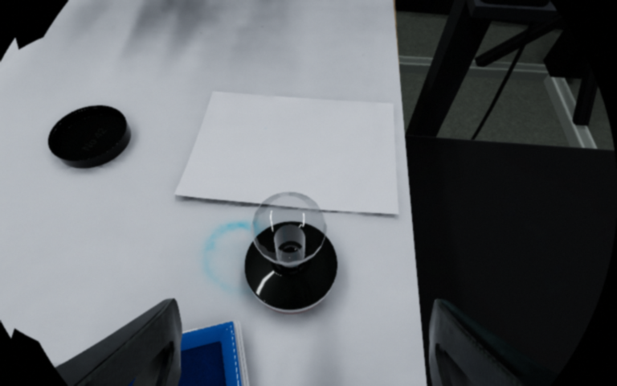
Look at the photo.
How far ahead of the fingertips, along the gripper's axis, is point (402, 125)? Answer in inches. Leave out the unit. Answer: 7.6
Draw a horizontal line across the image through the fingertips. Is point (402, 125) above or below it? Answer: Above.
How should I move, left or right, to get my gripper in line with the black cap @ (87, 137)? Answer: left
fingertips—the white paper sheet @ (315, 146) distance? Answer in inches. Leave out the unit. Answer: 6.7
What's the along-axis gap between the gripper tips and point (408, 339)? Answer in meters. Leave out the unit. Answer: 0.059
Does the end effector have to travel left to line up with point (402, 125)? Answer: No.
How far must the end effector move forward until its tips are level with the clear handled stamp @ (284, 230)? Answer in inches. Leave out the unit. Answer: 1.8
